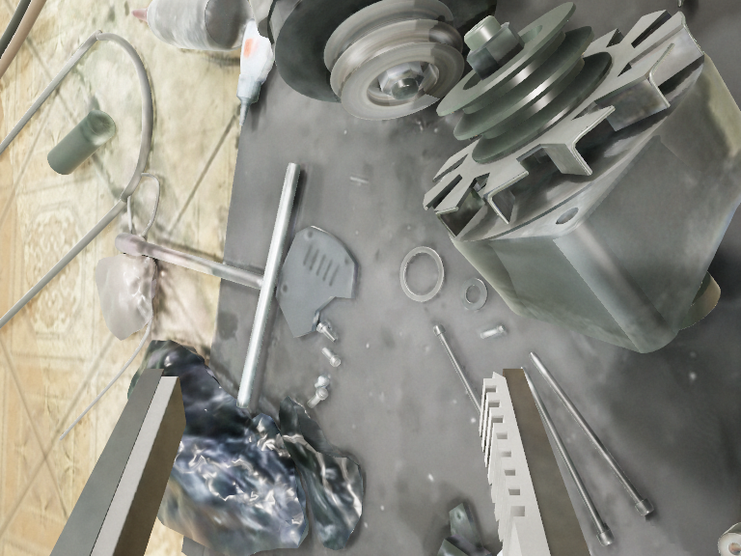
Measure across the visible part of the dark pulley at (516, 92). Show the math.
Physical size ≈ 7.1 cm
Endpoints: (459, 139), (593, 31)
Apparent size = √((593 - 459)² + (139 - 31)²) = 172 px
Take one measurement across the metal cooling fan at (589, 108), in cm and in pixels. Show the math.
Physical size ≈ 12.6 cm
Endpoints: (444, 227), (688, 29)
Apparent size = √((688 - 444)² + (227 - 29)²) = 314 px
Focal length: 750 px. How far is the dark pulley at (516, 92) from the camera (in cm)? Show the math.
Depth = focal length · physical size / apparent size = 750 · 7.1 / 172 = 31.0 cm
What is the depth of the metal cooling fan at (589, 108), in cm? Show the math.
Depth = focal length · physical size / apparent size = 750 · 12.6 / 314 = 30.1 cm
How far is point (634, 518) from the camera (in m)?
0.39
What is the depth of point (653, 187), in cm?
27.7
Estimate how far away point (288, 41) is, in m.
0.42
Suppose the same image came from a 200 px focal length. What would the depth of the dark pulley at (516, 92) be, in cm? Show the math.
Depth = focal length · physical size / apparent size = 200 · 7.1 / 172 = 8.3 cm
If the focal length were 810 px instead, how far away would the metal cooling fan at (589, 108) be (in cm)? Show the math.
Depth = focal length · physical size / apparent size = 810 · 12.6 / 314 = 32.5 cm
